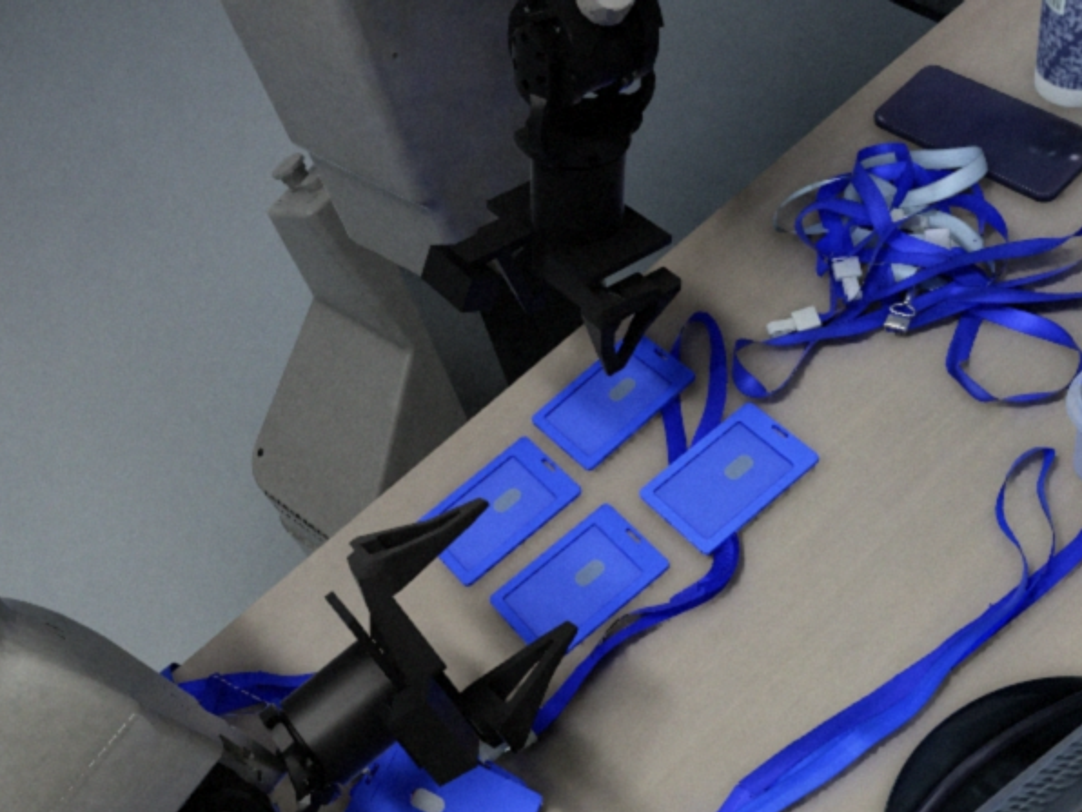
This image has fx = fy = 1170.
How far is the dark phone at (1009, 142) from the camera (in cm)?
94.4
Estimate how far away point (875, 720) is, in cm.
70.5
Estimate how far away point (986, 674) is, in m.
0.71
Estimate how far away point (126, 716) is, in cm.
53.7
